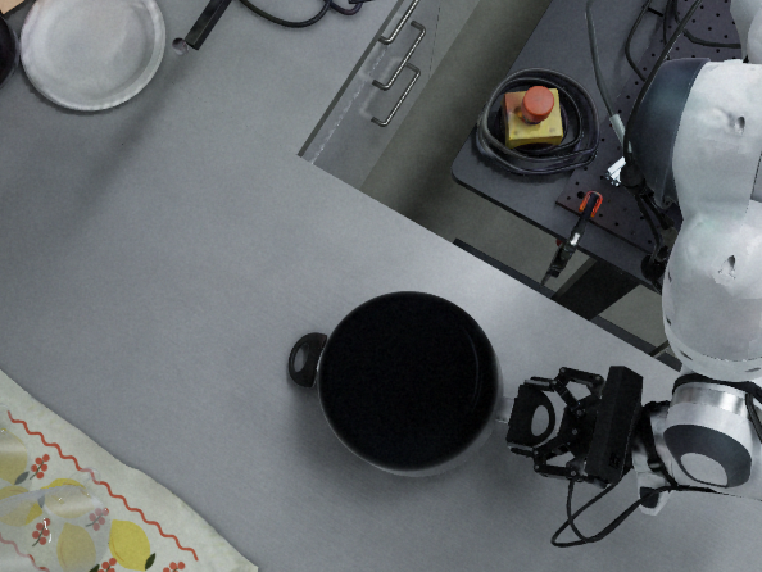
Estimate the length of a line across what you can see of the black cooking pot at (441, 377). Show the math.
Actual size ≈ 23.0 cm
Opposite edges: (354, 453), (483, 331)
Size in pixels = sqrt((483 - 354)^2 + (453 - 331)^2) = 178 px
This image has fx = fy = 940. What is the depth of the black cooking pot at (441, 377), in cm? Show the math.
Depth = focal length * actual size / size in pixels = 940 * 23.0 / 178 = 121.5 cm
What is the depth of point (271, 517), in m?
1.334
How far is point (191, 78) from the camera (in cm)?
148.7
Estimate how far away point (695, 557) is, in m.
1.275
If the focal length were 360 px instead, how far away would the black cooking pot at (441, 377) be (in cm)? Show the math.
Depth = focal length * actual size / size in pixels = 360 * 23.0 / 178 = 46.5 cm
